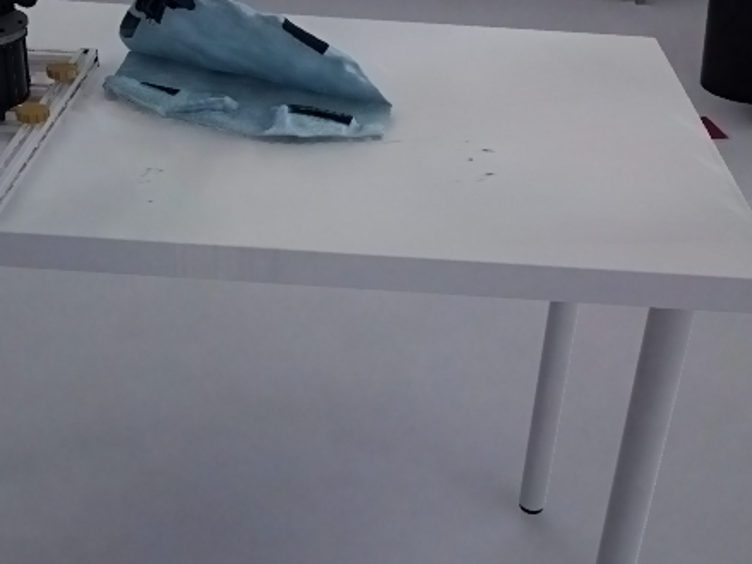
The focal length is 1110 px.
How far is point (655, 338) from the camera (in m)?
0.98
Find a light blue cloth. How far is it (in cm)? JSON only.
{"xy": [250, 67], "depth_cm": 114.2}
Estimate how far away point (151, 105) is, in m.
1.10
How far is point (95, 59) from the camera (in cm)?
119.1
